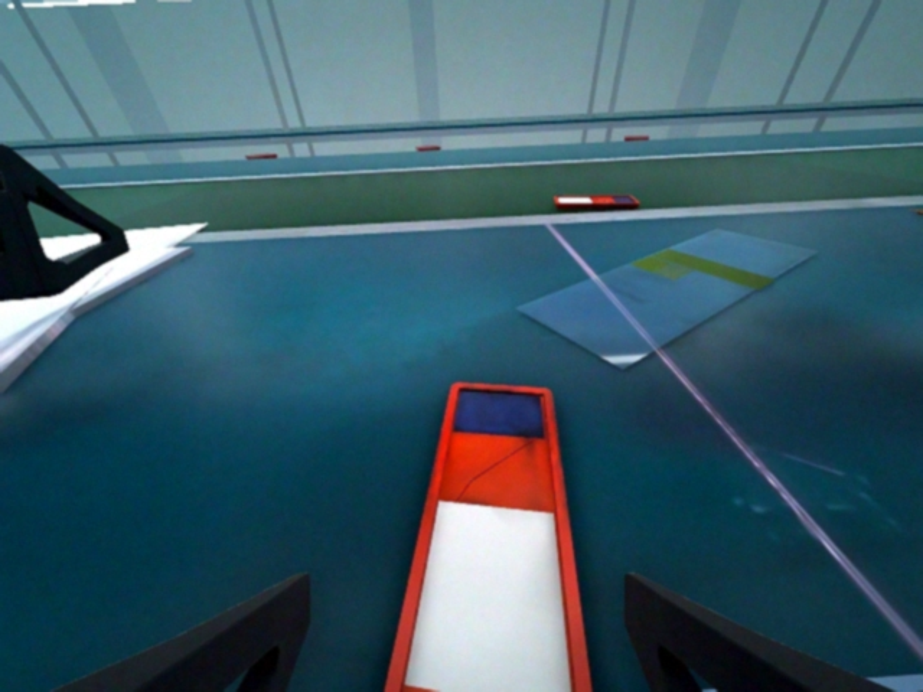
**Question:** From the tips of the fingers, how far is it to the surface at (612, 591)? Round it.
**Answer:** Distance is 5 centimetres.

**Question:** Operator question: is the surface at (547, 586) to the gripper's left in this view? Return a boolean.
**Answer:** false

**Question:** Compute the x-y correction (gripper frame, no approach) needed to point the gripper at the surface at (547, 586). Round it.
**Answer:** Move 3 centimetres right and 1 centimetre down.

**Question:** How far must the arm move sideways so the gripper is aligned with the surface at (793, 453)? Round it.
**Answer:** From here, 15 centimetres right.

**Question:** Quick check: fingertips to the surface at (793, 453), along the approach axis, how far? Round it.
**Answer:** The surface at (793, 453): 6 centimetres.

